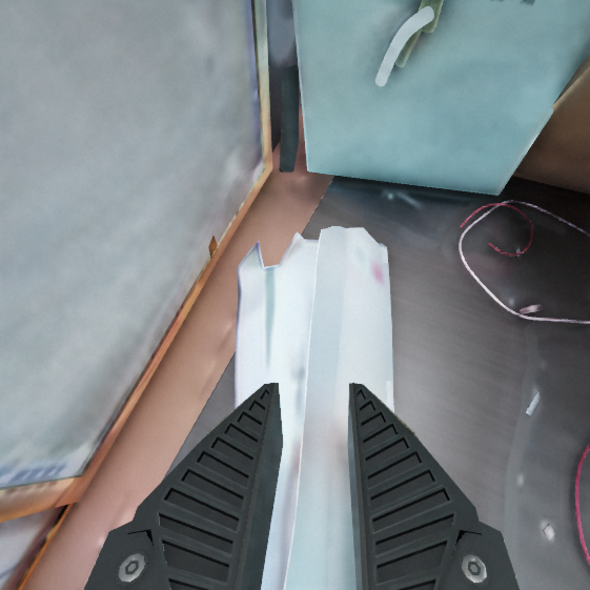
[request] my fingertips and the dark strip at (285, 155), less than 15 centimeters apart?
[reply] no
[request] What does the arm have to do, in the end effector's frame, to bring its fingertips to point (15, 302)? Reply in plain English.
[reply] Using the gripper's own axes, the move from the fingertips to point (15, 302) is 9.2 centimeters left, 3.5 centimeters up and 1.3 centimeters forward.
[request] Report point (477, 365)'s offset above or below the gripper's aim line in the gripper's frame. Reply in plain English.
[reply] In the gripper frame, the vertical correction needed to align with point (477, 365) is 4.9 centimeters down.
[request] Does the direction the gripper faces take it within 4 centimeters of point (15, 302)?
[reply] no
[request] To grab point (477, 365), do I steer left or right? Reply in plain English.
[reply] The side of the gripper that point (477, 365) is on is the right.
